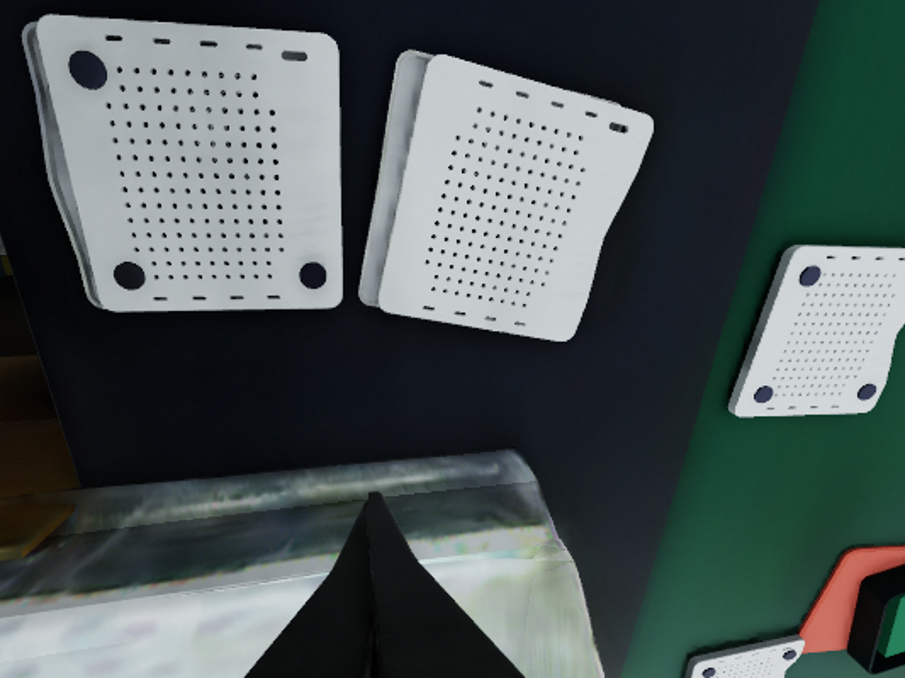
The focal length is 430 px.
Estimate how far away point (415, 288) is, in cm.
19.5
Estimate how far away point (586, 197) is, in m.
0.190
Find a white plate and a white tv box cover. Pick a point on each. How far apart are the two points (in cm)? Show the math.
White plate: at (306, 208), depth ≈ 17.8 cm
White tv box cover: at (603, 199), depth ≈ 19.2 cm
Offset across the image ≈ 13.0 cm
Depth offset = 19.2 - 17.8 = 1.4 cm
Straight-line distance = sqrt(offset across the image^2 + depth offset^2) = sqrt(13.0^2 + 1.4^2) = 13.1 cm
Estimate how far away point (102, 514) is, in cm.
21.8
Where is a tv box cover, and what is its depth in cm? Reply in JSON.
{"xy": [399, 101], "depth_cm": 17.5}
